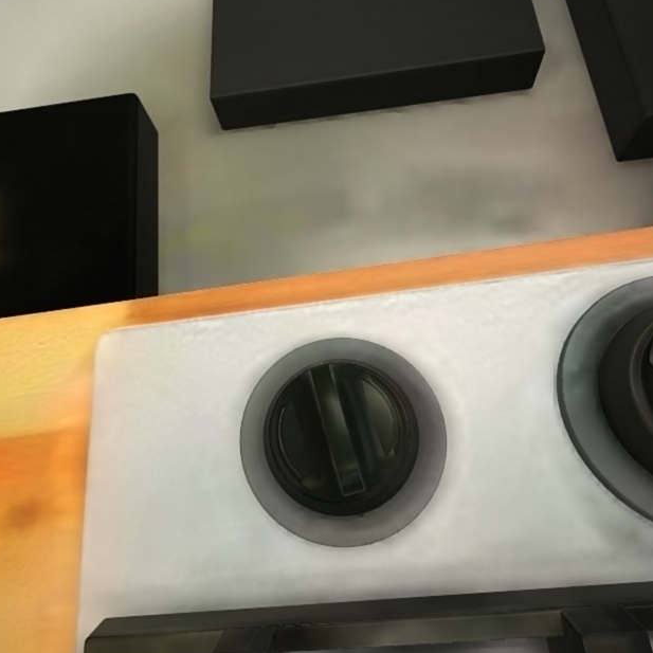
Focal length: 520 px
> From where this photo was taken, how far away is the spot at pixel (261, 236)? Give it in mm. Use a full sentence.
Relative to the camera, the spot at pixel (261, 236) sits at a depth of 829 millimeters.
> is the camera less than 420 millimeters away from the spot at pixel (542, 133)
Nope
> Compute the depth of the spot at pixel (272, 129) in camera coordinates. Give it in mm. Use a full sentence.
The spot at pixel (272, 129) lies at roughly 902 millimeters from the camera.
